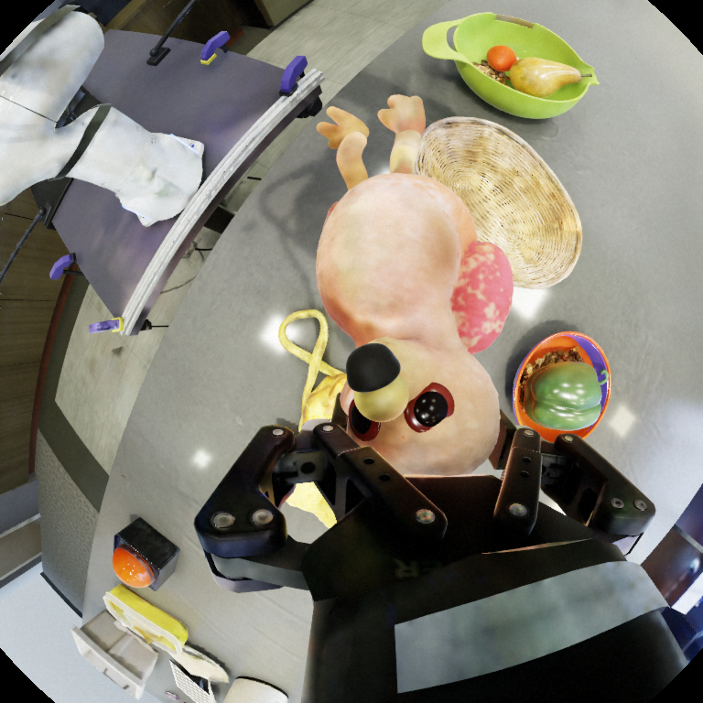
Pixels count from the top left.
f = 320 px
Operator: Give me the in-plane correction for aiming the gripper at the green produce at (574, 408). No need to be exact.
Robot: Shift 19 cm to the right and 5 cm down.
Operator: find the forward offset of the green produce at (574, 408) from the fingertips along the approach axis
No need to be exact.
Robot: Still 9 cm.
